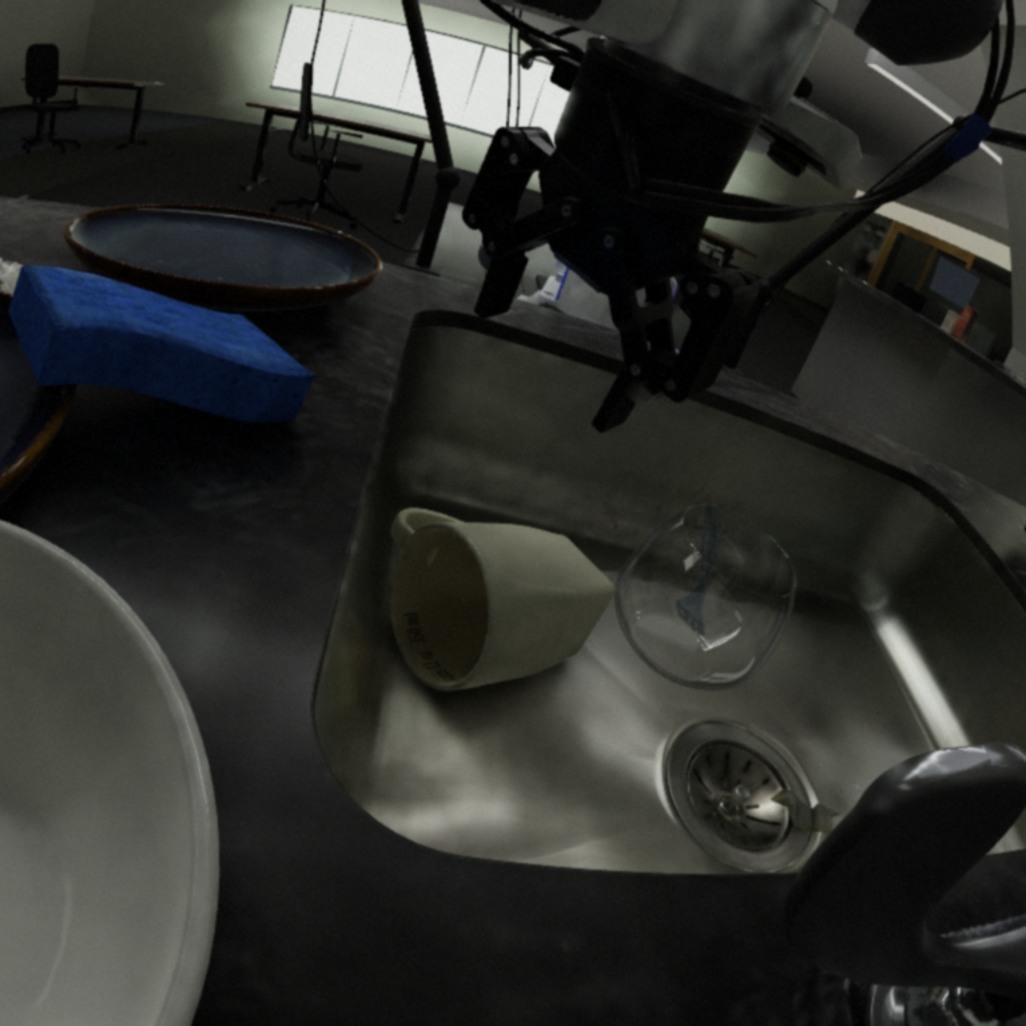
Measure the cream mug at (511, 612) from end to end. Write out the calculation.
Actual size ≈ 12.4 cm
Edges: (390, 592), (594, 627)
Size in pixels = √((594 − 390)² + (627 − 592)²) = 207 px
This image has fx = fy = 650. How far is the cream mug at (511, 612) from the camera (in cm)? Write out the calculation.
Depth = focal length × actual size / size in pixels = 650 × 12.4 / 207 = 38.9 cm
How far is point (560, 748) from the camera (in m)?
0.356
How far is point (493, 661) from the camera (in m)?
0.320
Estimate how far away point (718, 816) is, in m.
0.356
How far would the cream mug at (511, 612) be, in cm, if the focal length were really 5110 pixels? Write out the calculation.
Depth = focal length × actual size / size in pixels = 5110 × 12.4 / 207 = 306.1 cm
